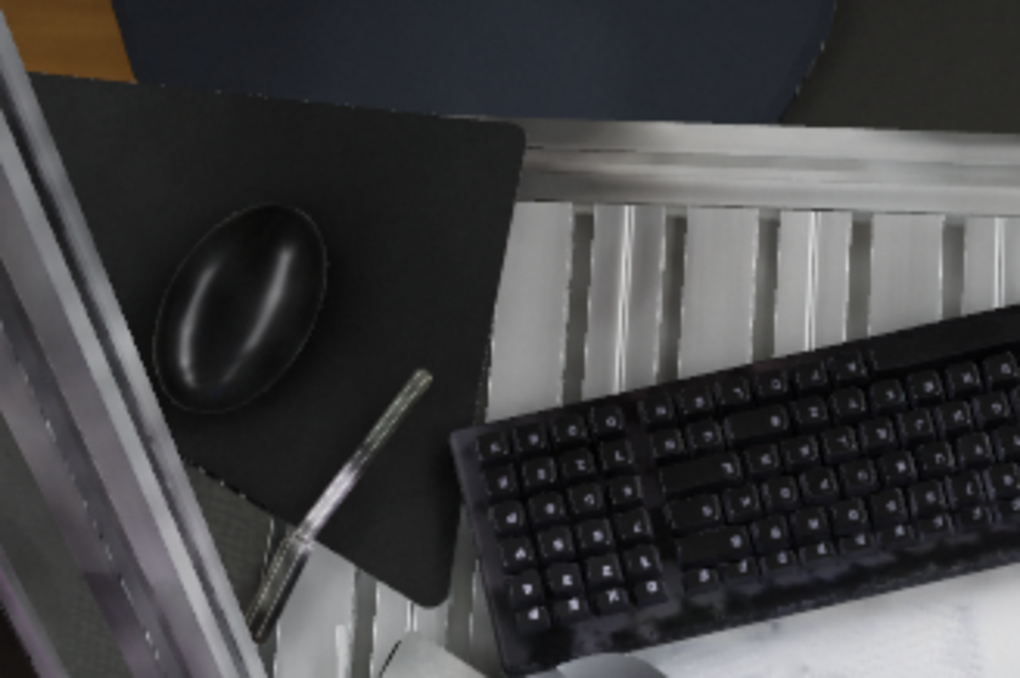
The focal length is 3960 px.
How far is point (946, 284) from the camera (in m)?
1.702
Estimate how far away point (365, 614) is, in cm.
165.4
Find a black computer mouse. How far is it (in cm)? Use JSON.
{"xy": [256, 265], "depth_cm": 165.9}
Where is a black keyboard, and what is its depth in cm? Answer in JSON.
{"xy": [710, 505], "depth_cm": 163.1}
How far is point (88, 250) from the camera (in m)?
1.003
